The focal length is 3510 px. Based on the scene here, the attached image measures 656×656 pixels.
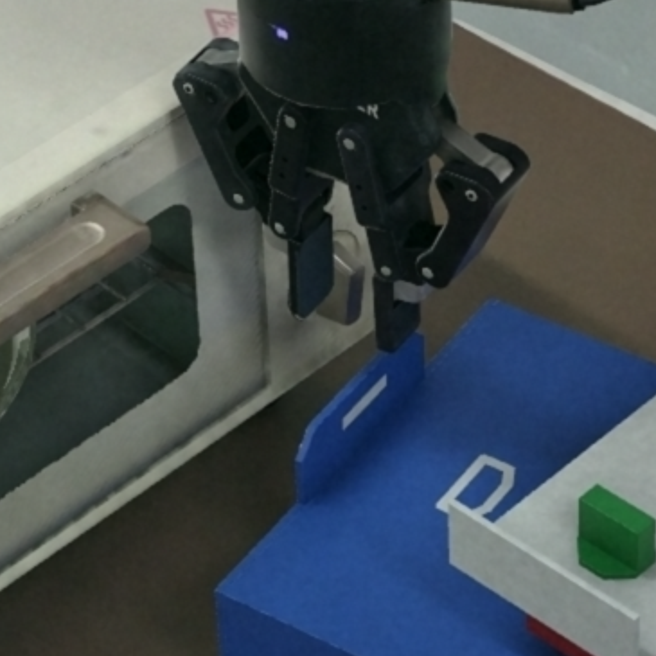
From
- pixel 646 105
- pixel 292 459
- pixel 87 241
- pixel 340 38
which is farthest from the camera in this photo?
pixel 646 105

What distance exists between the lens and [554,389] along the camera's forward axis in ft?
4.476

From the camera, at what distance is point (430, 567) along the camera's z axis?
1.294m

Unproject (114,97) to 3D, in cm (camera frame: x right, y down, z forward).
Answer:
(-7.9, -8.5, 129.4)

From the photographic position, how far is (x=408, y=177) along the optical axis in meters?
1.235

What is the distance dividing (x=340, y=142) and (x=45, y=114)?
125 mm

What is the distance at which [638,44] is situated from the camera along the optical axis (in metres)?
2.486

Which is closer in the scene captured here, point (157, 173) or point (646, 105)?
point (157, 173)

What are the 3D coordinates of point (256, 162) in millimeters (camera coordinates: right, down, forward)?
(-26, -61, 1289)

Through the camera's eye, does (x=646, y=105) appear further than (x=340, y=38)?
Yes

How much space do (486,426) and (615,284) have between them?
0.621 feet

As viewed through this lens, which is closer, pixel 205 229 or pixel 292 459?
pixel 205 229

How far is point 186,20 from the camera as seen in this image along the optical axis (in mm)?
1328

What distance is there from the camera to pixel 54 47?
1.318 meters

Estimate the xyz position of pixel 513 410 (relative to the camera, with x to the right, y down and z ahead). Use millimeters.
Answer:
(71, 32, 1356)

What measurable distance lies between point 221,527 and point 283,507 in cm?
2.7

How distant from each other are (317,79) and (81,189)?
12.7cm

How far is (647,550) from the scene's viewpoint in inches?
48.02

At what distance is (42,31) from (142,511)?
214 mm

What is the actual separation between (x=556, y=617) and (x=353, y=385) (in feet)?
0.516

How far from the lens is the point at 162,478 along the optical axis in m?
1.439

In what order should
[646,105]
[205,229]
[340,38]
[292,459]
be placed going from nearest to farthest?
1. [340,38]
2. [205,229]
3. [292,459]
4. [646,105]

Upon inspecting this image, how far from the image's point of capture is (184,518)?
1421 millimetres
